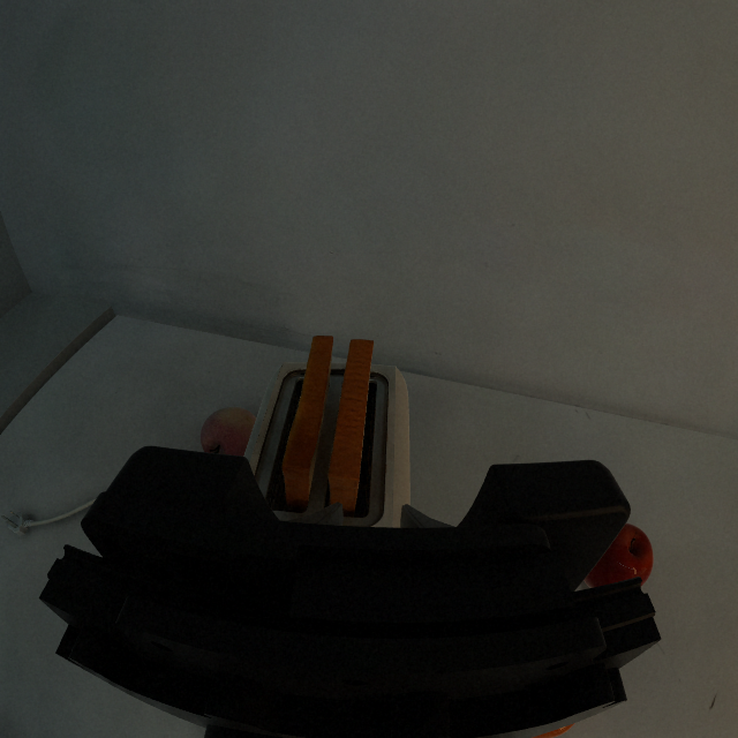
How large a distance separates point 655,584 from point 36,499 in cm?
83.8

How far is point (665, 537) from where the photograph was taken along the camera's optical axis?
0.332 metres

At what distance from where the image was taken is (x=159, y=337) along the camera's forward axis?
64.8 cm

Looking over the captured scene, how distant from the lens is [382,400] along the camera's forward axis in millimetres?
307

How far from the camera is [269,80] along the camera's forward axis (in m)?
0.340

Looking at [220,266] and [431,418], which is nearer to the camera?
[431,418]

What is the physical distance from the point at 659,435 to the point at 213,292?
784 mm

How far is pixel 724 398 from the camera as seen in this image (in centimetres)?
40.1

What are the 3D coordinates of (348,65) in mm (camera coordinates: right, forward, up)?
(-22, 310, 334)

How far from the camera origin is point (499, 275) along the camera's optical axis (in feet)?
1.409

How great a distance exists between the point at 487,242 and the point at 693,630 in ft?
1.791

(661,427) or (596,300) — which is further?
(661,427)

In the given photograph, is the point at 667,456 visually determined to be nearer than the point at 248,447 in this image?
No

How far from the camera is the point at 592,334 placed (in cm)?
43.5

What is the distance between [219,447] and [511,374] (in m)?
0.415

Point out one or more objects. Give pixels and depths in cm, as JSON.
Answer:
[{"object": "white power cord", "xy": [20, 521], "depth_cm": 32.0}]

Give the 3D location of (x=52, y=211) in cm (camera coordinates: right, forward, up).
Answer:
(-74.4, 58.7, 37.0)

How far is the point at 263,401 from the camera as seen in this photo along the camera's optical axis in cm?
30.6
